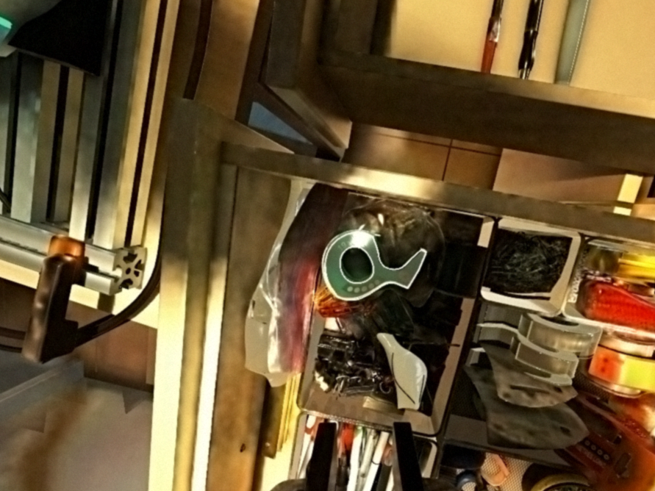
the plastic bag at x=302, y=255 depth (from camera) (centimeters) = 31.5
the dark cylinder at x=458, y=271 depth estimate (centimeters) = 29.2
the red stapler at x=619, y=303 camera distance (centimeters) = 27.6
